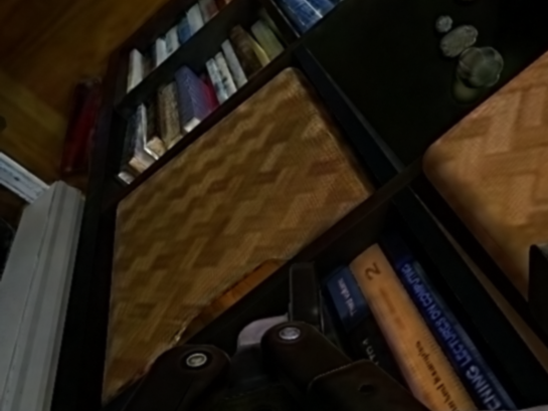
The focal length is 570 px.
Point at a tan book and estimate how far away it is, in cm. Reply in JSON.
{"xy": [391, 297], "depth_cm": 40.1}
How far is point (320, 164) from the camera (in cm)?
53.4
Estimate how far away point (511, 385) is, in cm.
34.6
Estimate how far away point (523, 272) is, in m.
0.302
